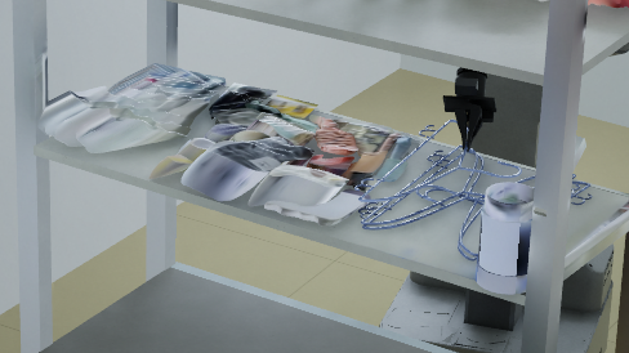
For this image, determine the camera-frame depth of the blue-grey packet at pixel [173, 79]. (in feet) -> About 15.0 feet.
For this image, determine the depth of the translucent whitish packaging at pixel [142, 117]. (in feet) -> About 14.4 feet.
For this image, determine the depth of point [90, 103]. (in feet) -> About 14.4 feet.
